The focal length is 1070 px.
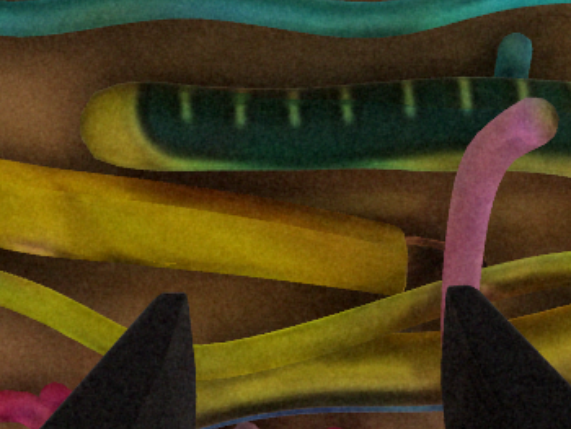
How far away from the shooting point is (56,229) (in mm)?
206

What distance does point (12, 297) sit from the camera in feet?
0.68

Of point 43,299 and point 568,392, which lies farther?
point 43,299

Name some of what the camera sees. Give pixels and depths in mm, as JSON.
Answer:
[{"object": "pink bent rod", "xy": [460, 245], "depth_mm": 177}, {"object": "yellow utility knife", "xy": [20, 201], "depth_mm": 203}]

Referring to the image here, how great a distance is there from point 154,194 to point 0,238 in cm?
3.0

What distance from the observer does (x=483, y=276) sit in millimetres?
202

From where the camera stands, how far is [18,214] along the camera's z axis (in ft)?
0.67

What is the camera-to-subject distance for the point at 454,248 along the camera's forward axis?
179mm

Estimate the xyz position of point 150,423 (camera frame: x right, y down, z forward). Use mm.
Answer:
(-11, 17, 91)

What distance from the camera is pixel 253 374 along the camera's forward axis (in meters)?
0.21

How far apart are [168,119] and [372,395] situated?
68 mm

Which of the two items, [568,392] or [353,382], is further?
[353,382]

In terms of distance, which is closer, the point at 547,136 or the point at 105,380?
the point at 105,380

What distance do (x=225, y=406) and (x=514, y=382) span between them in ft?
0.43

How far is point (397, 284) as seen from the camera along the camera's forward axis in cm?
21.1

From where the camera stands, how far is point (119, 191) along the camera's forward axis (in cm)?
20.6

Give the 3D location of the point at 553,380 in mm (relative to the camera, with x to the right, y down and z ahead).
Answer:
(22, 14, 89)
